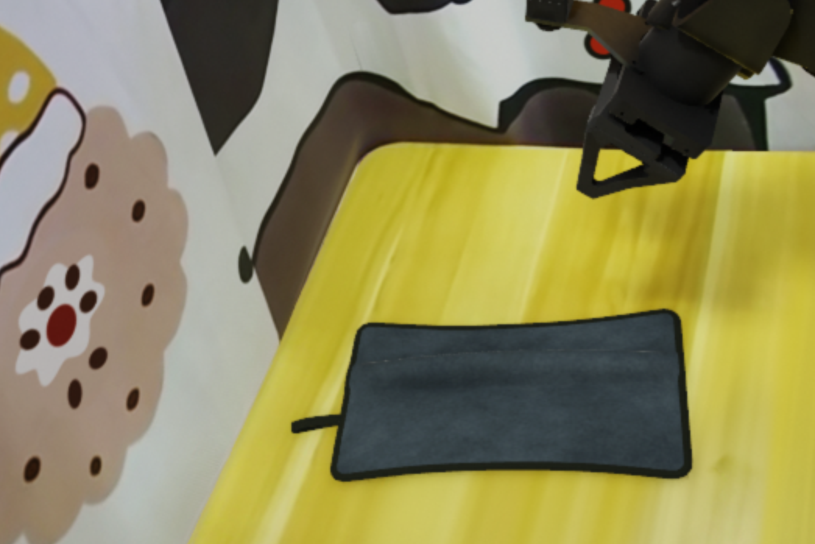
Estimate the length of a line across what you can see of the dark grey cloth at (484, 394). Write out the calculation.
Real size ≈ 26.9 cm
Opposite edges: (342, 396), (686, 393)
Size in pixels = √((686 − 342)² + (396 − 393)²) = 344 px
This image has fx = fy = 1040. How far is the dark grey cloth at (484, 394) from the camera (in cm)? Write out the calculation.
Depth = focal length × real size ÷ size in pixels = 1040 × 26.9 ÷ 344 = 81.3 cm
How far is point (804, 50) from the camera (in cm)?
56.9
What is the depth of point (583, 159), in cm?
66.9
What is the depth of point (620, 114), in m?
0.62
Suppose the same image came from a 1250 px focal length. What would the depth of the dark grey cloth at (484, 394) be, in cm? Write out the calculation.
Depth = focal length × real size ÷ size in pixels = 1250 × 26.9 ÷ 344 = 97.7 cm
